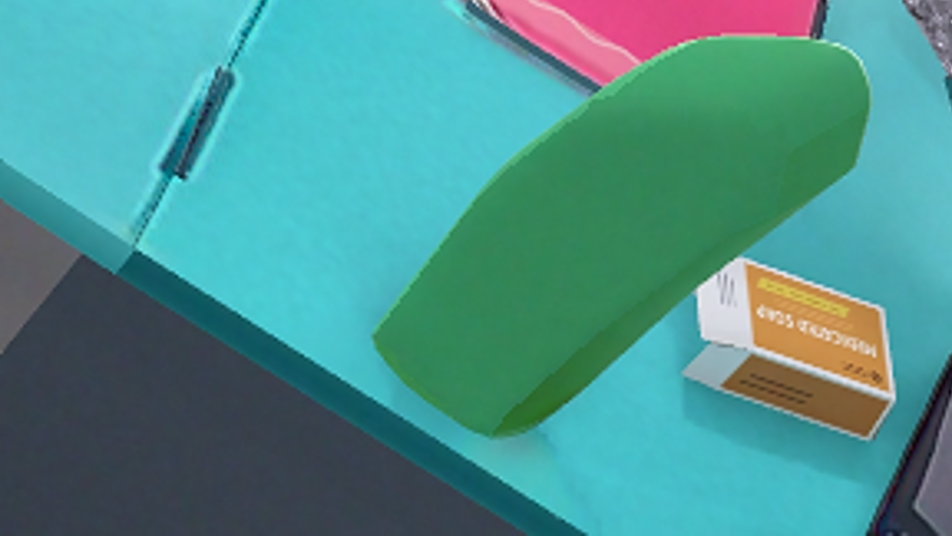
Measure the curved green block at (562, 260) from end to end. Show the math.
Actual span ≈ 25.1 cm
Opposite edges: (410, 386), (827, 43)
Span in pixels = √((827 − 410)² + (386 − 43)²) = 540 px
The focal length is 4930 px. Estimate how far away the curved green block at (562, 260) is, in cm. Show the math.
Depth = focal length × actual span ÷ span in pixels = 4930 × 25.1 ÷ 540 = 229.2 cm
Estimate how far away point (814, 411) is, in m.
2.386
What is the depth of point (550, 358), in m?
2.232
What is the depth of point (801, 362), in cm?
236.2
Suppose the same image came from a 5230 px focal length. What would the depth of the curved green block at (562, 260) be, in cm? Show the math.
Depth = focal length × actual span ÷ span in pixels = 5230 × 25.1 ÷ 540 = 243.1 cm
